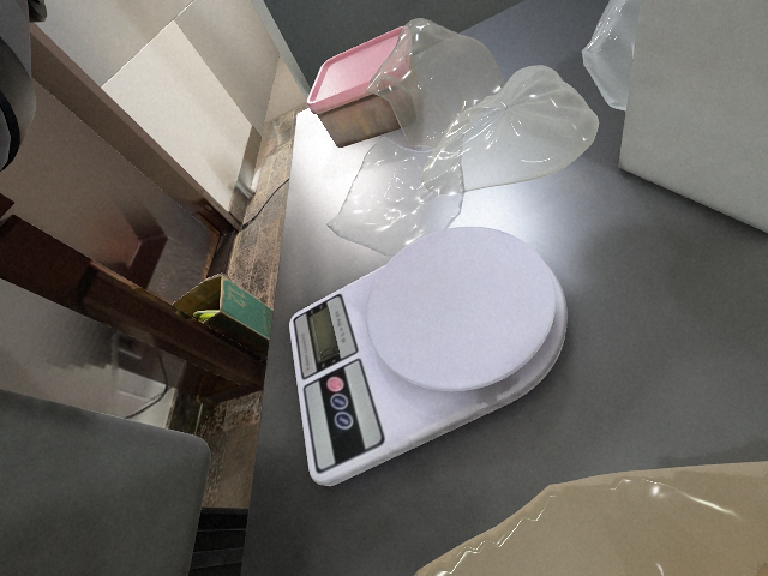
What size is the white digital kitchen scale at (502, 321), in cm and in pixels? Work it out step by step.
Actual span ≈ 21.4 cm
Edges: (299, 398), (556, 277)
Span in pixels = √((556 - 299)² + (398 - 277)²) = 284 px
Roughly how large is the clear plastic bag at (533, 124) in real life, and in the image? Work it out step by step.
Actual span ≈ 14.0 cm
Edges: (459, 181), (577, 92)
Span in pixels = √((577 - 459)² + (181 - 92)²) = 148 px
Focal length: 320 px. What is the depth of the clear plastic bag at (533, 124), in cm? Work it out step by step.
Distance = focal length · actual span / span in pixels = 320 · 14.0 / 148 = 30.3 cm
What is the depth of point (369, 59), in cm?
48.2
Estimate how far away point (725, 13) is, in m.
0.172
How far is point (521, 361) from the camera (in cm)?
19.7
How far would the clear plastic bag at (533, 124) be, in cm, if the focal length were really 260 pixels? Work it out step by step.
Distance = focal length · actual span / span in pixels = 260 · 14.0 / 148 = 24.6 cm
